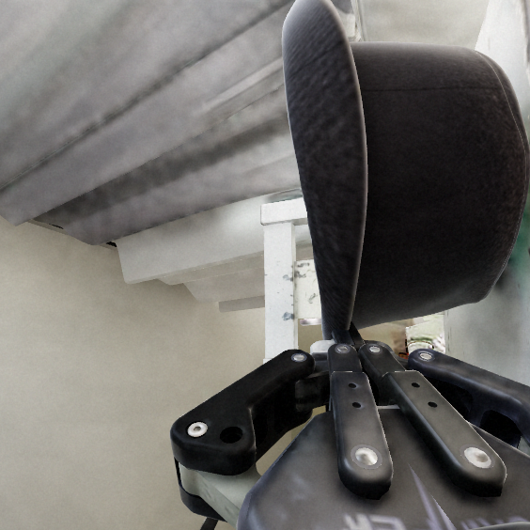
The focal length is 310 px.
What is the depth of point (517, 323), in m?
0.167
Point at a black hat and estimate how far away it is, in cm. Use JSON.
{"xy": [455, 141], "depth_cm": 12.1}
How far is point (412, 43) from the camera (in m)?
0.135
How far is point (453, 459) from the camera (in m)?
0.071
